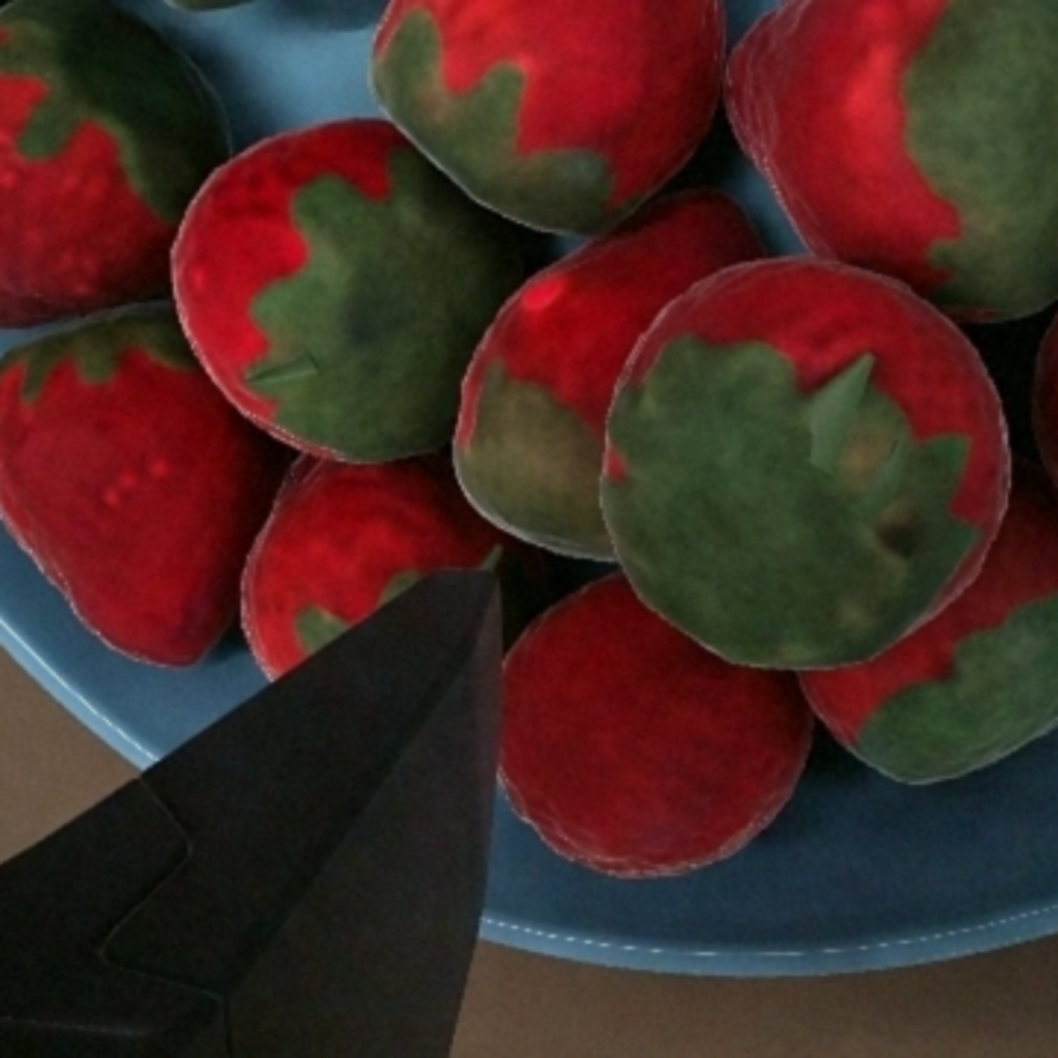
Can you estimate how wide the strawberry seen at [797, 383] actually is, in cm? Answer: About 3 cm
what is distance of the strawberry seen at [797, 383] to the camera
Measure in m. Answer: About 0.12 m
